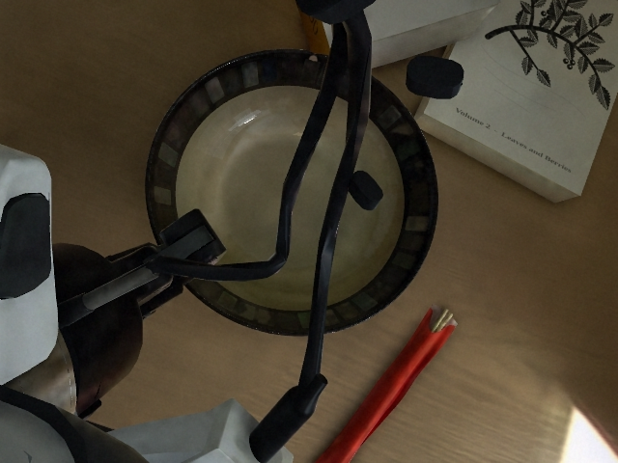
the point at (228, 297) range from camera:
355 millimeters
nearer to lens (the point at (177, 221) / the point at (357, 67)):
the point at (357, 67)
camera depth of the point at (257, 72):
375 millimeters
